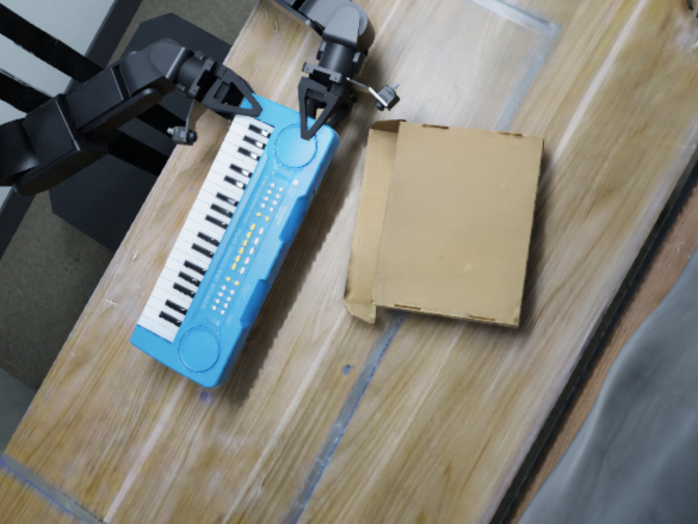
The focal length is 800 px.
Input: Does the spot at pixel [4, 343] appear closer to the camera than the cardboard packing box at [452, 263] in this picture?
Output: No
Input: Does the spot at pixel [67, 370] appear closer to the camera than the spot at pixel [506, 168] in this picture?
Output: No
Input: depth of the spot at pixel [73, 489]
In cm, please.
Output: 132cm
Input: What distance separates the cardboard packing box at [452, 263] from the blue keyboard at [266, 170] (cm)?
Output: 31cm
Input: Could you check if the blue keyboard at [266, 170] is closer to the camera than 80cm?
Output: No
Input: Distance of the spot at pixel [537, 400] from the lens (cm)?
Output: 117cm
